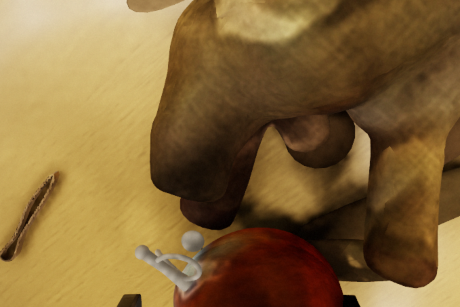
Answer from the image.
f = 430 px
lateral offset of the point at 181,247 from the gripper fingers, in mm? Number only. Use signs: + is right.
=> -32
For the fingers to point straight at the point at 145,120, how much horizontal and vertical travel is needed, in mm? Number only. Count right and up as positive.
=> (-47, +78)
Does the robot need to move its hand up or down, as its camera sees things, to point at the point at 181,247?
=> up
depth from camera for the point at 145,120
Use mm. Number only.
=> 211
